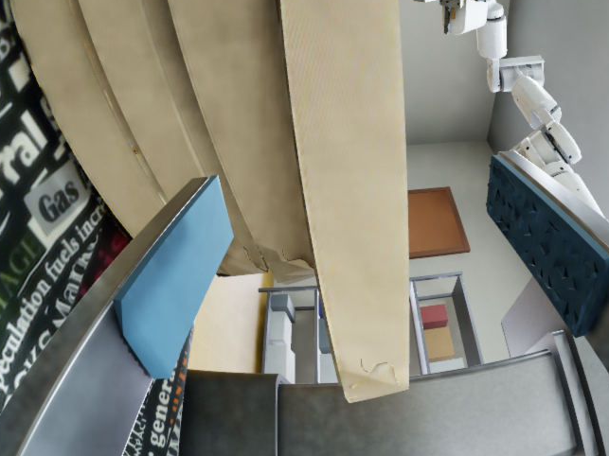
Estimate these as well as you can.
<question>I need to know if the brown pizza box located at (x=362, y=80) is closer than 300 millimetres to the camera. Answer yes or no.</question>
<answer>yes</answer>
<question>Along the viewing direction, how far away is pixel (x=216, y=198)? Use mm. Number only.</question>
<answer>93</answer>
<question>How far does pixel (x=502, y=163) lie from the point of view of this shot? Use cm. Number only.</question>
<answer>7.7</answer>
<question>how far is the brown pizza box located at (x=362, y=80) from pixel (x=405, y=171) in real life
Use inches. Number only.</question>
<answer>1.6</answer>
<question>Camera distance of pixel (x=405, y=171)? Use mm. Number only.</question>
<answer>128</answer>
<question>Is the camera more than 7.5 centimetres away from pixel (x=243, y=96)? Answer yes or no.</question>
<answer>yes</answer>
